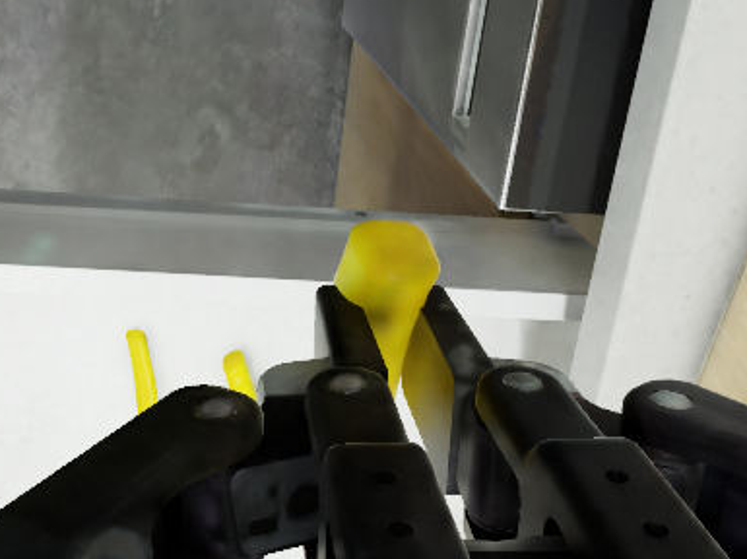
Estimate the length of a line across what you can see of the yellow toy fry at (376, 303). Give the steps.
True size ≈ 1.4 cm
Edge pixels: (339, 290), (417, 317)
Size in the image = sqrt((417 - 339)^2 + (317 - 290)^2) = 83 px
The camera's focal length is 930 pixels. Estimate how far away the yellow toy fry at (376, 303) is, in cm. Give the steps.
Depth = focal length * true size / size in the image = 930 * 1.4 / 83 = 15.7 cm
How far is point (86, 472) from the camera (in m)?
0.11
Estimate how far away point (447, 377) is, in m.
0.14
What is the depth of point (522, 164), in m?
0.39
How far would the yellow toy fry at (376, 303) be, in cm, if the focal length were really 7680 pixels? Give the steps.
Depth = focal length * true size / size in the image = 7680 * 1.4 / 83 = 129.5 cm
